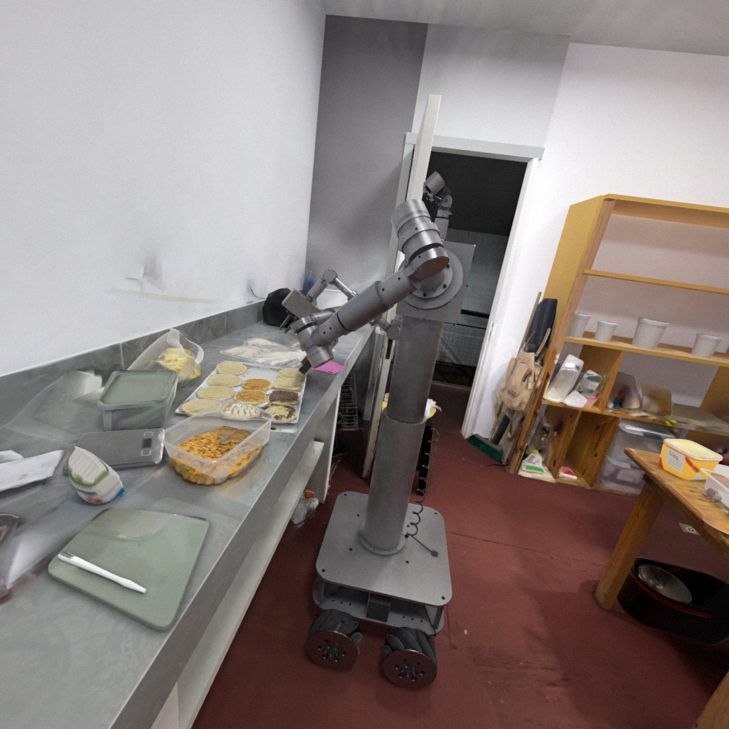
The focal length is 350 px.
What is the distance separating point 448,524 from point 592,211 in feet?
6.587

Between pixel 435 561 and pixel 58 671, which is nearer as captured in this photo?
pixel 58 671

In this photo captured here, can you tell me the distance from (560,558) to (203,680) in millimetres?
1750

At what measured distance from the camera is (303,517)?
1.823 meters

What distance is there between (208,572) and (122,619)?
0.346 feet

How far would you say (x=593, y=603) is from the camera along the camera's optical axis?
62.95 inches

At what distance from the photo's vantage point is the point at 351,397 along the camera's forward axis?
2.763 metres

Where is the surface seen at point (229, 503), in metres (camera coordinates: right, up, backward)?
(-0.247, -0.255, -0.643)

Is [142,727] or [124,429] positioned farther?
[124,429]

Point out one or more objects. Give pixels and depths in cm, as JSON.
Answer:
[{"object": "margarine tub", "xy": [677, 455], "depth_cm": 130.2}, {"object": "grey green flat lid", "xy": [125, 549], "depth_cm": 51.5}, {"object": "long white utensil", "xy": [90, 568], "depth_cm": 47.2}]

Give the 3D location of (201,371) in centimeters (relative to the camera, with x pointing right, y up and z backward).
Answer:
(-56.2, -2.3, -121.0)

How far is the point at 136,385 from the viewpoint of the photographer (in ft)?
2.900

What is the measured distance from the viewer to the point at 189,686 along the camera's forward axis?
797mm

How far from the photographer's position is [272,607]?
138.1 centimetres

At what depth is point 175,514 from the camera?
0.591 m

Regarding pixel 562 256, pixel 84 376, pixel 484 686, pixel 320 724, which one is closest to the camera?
pixel 84 376

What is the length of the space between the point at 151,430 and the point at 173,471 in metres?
0.156

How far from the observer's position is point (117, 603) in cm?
44.2
